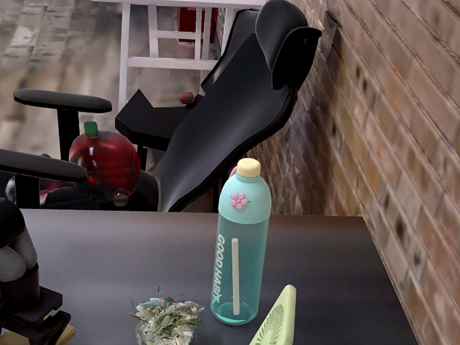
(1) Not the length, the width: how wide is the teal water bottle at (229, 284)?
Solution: about 7.5 cm
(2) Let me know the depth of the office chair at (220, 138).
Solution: about 201.7 cm
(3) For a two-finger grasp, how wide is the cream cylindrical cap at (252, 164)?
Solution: about 3.4 cm
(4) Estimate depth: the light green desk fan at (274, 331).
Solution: about 110.0 cm
